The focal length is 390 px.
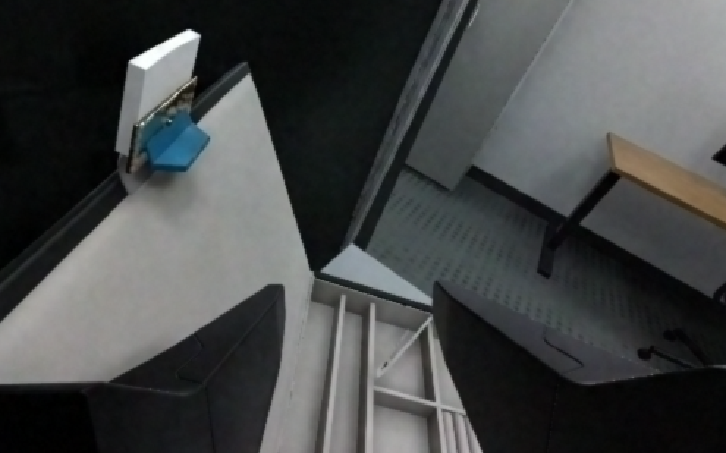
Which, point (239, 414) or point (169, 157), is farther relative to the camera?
point (169, 157)

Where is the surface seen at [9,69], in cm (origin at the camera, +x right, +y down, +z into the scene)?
(-15.5, -6.9, 15.8)

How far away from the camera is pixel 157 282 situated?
0.132 metres

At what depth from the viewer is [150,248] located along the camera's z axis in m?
0.130

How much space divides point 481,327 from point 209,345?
0.169ft

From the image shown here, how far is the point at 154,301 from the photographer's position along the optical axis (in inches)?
5.10

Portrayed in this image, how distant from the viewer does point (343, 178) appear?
21.72 inches

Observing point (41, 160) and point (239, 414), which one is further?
point (41, 160)

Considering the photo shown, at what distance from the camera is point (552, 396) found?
61 mm

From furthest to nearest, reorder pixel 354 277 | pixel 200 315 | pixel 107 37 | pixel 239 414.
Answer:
pixel 354 277, pixel 107 37, pixel 200 315, pixel 239 414

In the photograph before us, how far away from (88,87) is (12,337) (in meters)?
0.157

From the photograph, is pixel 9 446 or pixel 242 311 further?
pixel 242 311

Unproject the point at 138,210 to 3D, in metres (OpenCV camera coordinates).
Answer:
(-0.076, -0.006, 0.127)

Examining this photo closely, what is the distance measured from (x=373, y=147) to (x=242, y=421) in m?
0.531

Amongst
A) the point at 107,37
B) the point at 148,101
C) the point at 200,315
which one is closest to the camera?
the point at 148,101

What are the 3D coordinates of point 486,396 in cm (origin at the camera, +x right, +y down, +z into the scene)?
(2.4, 3.3, 8.1)

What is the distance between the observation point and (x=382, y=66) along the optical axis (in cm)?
45.3

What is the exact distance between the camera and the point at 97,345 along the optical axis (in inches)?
4.15

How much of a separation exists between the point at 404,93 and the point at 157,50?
47.2 cm

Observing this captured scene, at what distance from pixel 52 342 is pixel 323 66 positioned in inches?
12.53

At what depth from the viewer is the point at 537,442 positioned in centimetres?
6.6

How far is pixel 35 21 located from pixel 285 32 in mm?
166

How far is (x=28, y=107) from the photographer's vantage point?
0.173 metres
